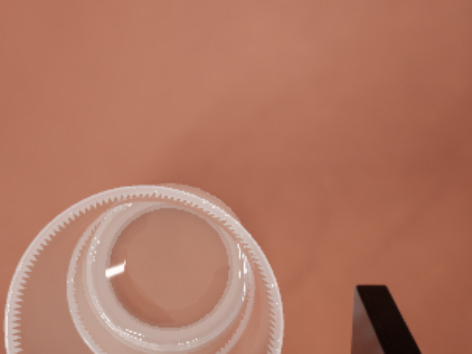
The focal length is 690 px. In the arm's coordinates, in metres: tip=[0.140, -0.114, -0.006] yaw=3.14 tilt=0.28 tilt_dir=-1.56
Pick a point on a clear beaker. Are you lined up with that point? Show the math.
Clear beaker: pixel (123, 274)
Spot straight below the gripper: (166, 276)
Error right in the picture ~ -0.012 m
Error up in the picture ~ 0.001 m
Picture right, in the arm's axes = (cos(yaw), sin(yaw)) = (cos(3.14), sin(3.14)) = (-1.000, 0.002)
Picture up, in the arm's axes = (-sin(yaw), cos(yaw)) = (-0.002, -1.000)
Move = error right * picture right + error up * picture up = -0.012 * (-1.000, 0.002) + 0.001 * (-0.002, -1.000) = (0.012, -0.001) m
Goal = tip + move = (0.140, -0.114) + (0.012, -0.001) = (0.152, -0.115) m
Distance to move = sqrt(0.012**2 + (-0.001)**2) = 0.012 m
Lined up (within 0.02 m)? 0.012 < 0.02, so yes
